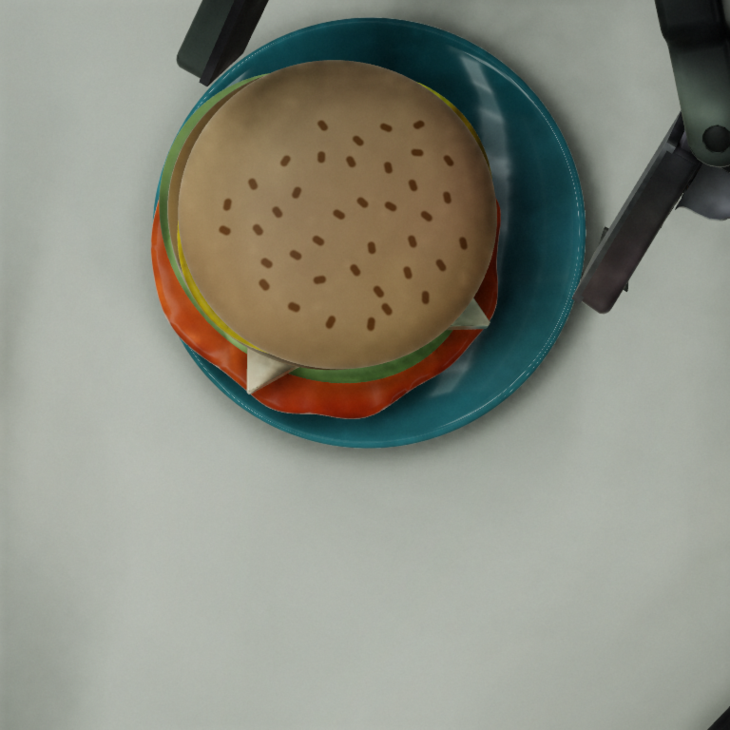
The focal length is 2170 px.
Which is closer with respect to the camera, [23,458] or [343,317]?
[343,317]

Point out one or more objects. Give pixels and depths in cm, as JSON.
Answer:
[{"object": "toy hamburger", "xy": [259, 270], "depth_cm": 44.1}]

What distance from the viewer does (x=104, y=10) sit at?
513mm

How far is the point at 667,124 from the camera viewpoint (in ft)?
1.68

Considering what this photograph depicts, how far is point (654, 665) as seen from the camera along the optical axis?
0.51 m

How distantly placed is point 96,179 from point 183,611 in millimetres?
103

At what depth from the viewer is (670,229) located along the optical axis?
0.51 m

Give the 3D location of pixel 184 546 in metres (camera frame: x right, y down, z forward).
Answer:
(-0.042, 0.042, 0.506)

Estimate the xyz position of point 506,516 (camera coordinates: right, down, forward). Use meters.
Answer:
(0.033, 0.035, 0.507)

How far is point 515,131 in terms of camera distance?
1.651 feet

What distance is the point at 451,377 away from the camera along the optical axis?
50.1 centimetres

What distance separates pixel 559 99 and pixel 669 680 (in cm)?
13.8

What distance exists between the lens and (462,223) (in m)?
0.45

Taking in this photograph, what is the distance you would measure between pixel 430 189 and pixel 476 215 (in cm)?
1.2

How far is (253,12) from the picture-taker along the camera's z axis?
43.3 cm

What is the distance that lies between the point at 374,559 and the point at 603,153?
10.9 cm

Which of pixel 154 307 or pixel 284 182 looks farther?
pixel 154 307
